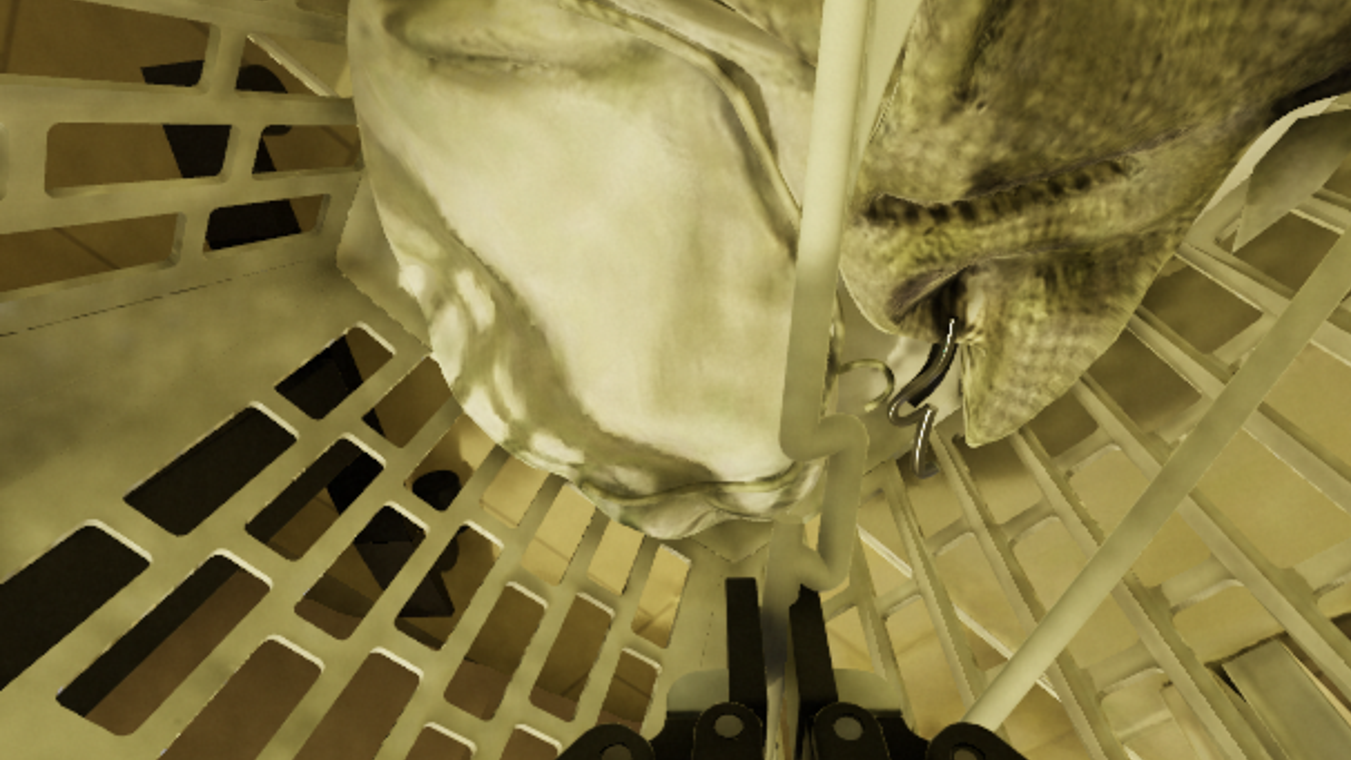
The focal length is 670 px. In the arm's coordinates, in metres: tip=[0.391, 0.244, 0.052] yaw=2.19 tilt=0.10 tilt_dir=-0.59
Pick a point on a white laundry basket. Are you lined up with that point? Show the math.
White laundry basket: at (123, 337)
Spot straight below the gripper: (775, 380)
Offset right in the picture ≈ -0.236 m
Offset up in the picture ≈ 0.023 m
Picture right, in the arm's axes = (cos(yaw), sin(yaw)) = (cos(2.19), sin(2.19)) = (-0.580, 0.814)
Picture up, in the arm's axes = (-sin(yaw), cos(yaw)) = (-0.814, -0.580)
Move = offset right · picture right + offset up · picture up = -0.236 · (-0.580, 0.814) + 0.023 · (-0.814, -0.580) = (0.118, -0.205) m
Goal = tip + move = (0.391, 0.244) + (0.118, -0.205) = (0.509, 0.039) m
Length of the move = √(0.118² + (-0.205)²) = 0.237 m
Lined up (within 0.02 m)? 0.237 ≥ 0.02, so no
